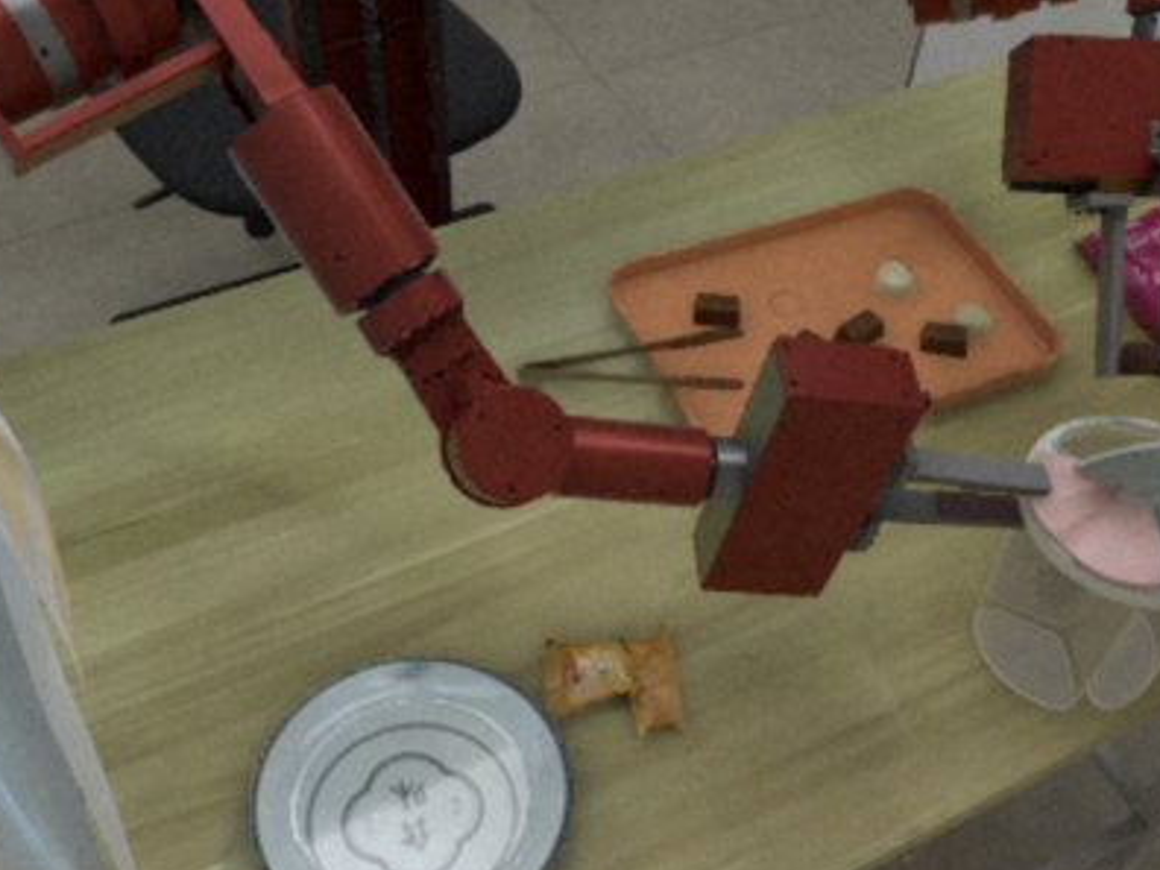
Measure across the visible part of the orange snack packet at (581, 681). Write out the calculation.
Actual size: about 5.4 cm
Edges: (545, 681), (632, 681)
Size in pixels = 632 - 545 = 87 px
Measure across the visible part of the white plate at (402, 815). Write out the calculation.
Actual size: about 18.5 cm
Edges: (246, 802), (574, 802)
Size in pixels = 574 - 246 = 328 px
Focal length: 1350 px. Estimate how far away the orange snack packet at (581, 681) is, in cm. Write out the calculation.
Distance from the camera = focal length * actual size / size in pixels = 1350 * 5.4 / 87 = 83.8 cm
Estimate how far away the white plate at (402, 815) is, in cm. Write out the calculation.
Distance from the camera = focal length * actual size / size in pixels = 1350 * 18.5 / 328 = 76.1 cm
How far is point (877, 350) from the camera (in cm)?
69.4
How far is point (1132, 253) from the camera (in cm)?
109.0
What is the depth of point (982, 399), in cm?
101.8
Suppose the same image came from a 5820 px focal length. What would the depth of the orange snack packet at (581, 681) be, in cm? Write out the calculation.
Distance from the camera = focal length * actual size / size in pixels = 5820 * 5.4 / 87 = 361.2 cm
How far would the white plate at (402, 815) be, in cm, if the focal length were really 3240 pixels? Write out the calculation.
Distance from the camera = focal length * actual size / size in pixels = 3240 * 18.5 / 328 = 182.7 cm
